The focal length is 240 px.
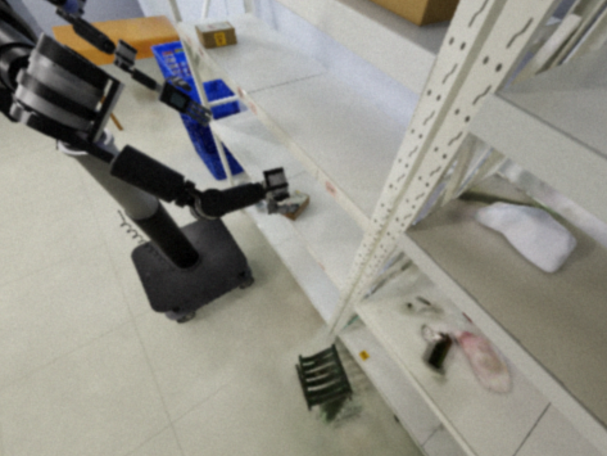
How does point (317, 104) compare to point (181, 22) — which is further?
point (181, 22)

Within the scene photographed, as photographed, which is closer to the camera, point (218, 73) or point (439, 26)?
point (439, 26)

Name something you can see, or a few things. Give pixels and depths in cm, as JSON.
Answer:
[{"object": "green stool", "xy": [318, 359], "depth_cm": 142.1}, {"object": "brown parcel", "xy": [205, 36], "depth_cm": 115.6}, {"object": "white shelf", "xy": [401, 50], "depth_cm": 38.1}]

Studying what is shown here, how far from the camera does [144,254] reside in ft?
5.61

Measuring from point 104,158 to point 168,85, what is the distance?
3.369 ft

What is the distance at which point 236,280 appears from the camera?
1.78m

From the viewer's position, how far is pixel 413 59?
36.8 centimetres

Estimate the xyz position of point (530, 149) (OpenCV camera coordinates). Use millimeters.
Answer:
(276, -89, 278)

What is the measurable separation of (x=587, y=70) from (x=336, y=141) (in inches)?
22.36

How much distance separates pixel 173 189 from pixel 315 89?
2.308 ft

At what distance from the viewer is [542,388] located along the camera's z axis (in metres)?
0.36

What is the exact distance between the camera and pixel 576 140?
0.24 metres

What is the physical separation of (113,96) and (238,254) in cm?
125.3

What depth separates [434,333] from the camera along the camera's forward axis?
2.830 ft

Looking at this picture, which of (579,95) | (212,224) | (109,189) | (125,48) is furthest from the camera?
(212,224)

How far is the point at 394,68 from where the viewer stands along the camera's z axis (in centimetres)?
40.1

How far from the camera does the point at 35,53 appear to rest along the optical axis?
1.626ft

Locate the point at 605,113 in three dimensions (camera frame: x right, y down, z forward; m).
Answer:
(0.370, -0.134, 0.279)
